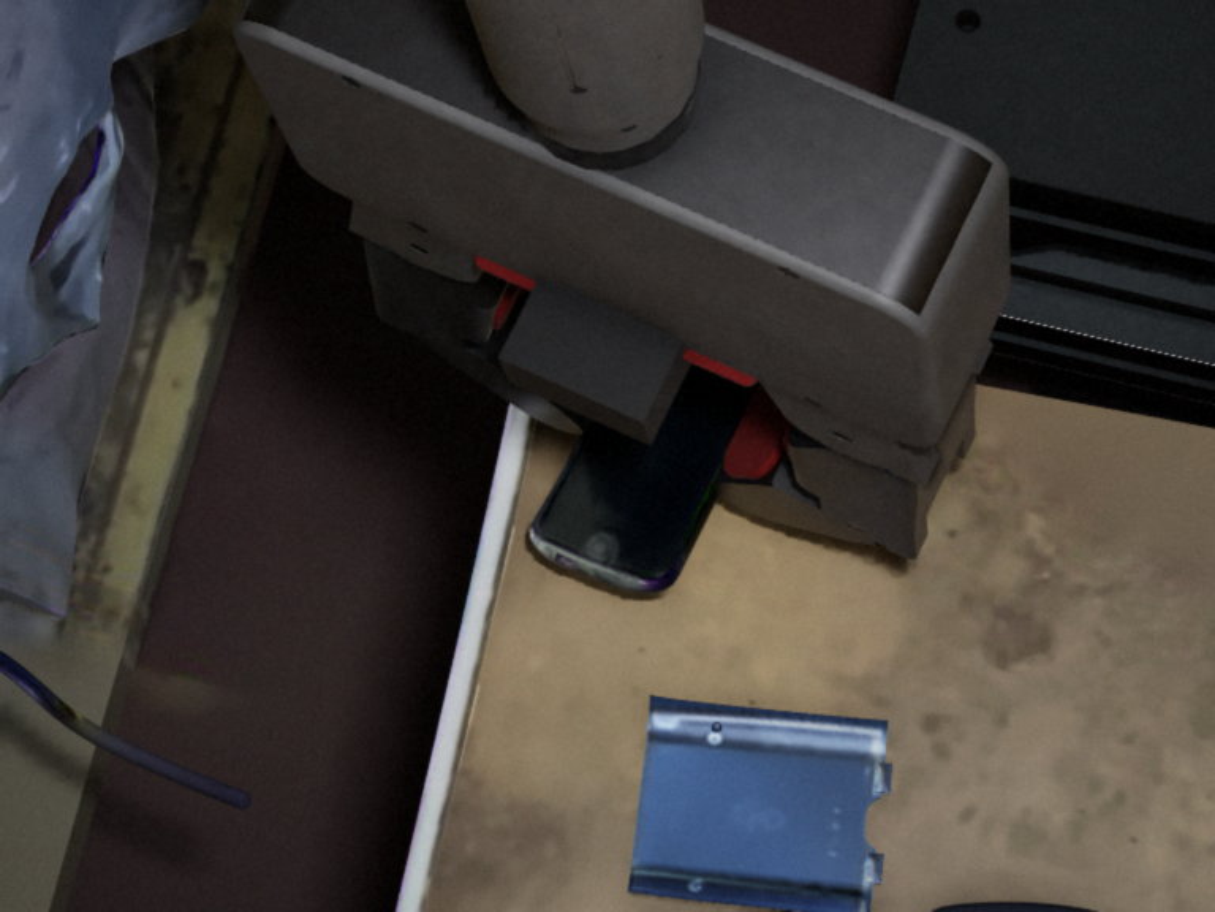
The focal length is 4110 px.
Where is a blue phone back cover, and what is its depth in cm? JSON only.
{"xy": [764, 773], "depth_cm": 118.9}
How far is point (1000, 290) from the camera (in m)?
0.984
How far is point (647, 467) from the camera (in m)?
1.185
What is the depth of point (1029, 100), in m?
1.568
